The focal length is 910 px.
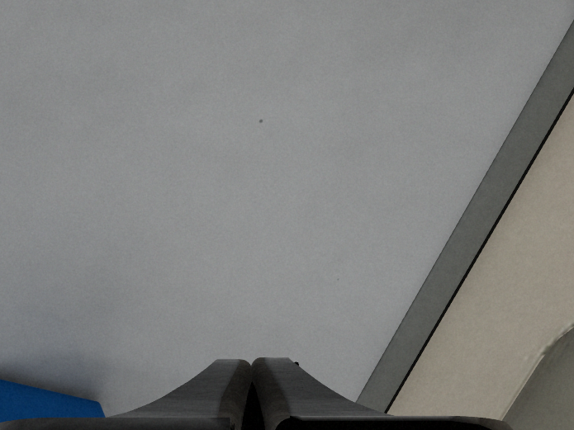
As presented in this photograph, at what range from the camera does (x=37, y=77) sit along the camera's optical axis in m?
0.252

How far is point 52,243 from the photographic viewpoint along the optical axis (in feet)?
0.920

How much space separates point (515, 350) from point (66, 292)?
230 millimetres

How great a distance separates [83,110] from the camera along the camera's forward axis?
0.862ft

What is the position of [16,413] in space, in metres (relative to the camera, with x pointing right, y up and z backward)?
(-0.084, -0.061, -0.283)

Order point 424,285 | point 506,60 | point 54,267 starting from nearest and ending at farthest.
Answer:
point 54,267 < point 506,60 < point 424,285

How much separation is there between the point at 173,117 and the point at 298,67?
0.043 metres

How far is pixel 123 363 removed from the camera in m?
0.316

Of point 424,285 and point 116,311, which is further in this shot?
point 424,285

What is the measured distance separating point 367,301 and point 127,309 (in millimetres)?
97

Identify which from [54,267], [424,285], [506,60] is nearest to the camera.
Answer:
[54,267]

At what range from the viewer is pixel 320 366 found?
1.181 ft

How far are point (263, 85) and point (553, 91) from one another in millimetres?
118

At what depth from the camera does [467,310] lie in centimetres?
40.4

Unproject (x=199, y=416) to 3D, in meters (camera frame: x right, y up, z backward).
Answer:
(-0.009, -0.022, -0.099)

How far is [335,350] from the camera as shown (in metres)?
0.360

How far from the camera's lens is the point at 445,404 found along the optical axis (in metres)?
0.430

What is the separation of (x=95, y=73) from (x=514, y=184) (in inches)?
6.84

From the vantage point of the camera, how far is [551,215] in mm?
397

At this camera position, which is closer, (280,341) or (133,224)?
(133,224)

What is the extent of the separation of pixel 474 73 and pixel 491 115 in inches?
0.84

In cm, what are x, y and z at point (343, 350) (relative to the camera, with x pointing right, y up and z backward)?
(2.2, -5.3, -36.2)
